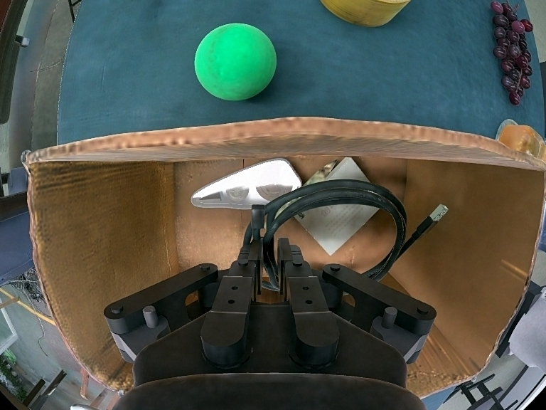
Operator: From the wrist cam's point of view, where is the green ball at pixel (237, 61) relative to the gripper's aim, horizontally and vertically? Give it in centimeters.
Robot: The move is 2.2 cm left and 12.7 cm up.
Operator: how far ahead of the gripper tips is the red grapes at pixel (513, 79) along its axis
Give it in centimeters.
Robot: The red grapes at pixel (513, 79) is 5.1 cm ahead.
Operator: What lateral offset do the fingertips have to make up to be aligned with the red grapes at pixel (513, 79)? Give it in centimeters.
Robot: 31.2 cm right, more or less.
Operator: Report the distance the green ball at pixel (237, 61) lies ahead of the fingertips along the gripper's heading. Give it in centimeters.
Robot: Approx. 1.0 cm.
